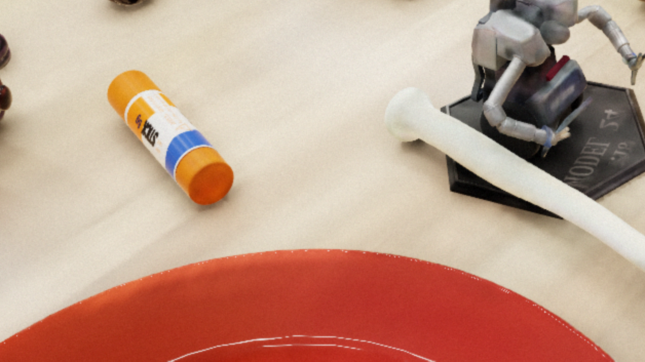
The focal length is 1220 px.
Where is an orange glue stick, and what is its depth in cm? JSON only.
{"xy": [197, 172], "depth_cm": 46.5}
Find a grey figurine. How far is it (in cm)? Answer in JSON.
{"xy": [577, 138], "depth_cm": 49.1}
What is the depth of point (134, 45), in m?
0.575
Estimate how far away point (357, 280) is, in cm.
40.7
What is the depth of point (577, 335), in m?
0.378
